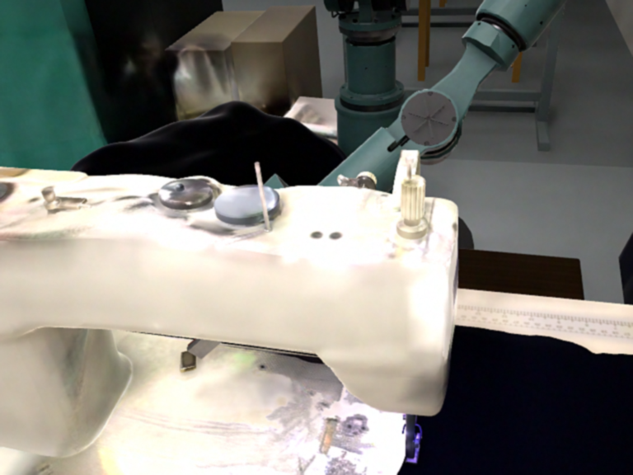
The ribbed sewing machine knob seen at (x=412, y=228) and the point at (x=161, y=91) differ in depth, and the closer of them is the ribbed sewing machine knob seen at (x=412, y=228).
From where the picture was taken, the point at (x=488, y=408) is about 51 centimeters away.
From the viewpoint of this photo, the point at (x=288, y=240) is 36 centimeters away.
